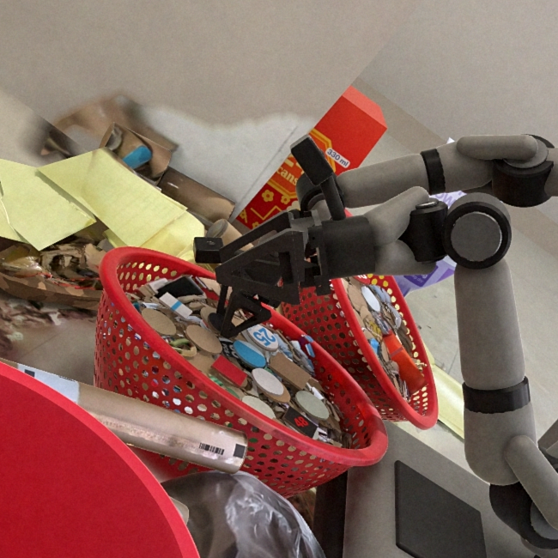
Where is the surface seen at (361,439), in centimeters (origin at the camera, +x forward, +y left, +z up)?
(154.5, -12.0, -23.2)

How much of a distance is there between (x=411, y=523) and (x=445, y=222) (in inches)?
21.48

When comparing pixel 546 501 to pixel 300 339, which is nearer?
pixel 546 501

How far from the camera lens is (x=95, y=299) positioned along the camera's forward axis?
1709mm

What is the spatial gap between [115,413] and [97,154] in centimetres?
86.7

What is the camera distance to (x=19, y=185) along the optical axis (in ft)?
5.611

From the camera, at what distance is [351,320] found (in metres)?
1.734

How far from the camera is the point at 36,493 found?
936 mm

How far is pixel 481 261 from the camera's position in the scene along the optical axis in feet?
3.213

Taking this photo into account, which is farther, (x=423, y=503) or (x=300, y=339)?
(x=300, y=339)

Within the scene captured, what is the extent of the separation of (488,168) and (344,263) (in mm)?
546

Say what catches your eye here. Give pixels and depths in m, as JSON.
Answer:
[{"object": "pale cardboard disc", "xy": [317, 412], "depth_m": 1.559}, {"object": "yellow paper sheet", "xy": [110, 186], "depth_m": 1.880}, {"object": "red basket", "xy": [358, 394], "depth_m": 1.613}]

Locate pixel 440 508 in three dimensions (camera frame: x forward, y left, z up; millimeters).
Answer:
(1461, -222, -315)

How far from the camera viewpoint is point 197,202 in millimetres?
2174

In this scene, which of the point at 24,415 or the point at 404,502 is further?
the point at 404,502

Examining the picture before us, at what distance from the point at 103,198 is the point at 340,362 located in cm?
49.2

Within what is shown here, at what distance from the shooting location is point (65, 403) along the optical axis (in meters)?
0.929

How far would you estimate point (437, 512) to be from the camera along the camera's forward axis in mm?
1447
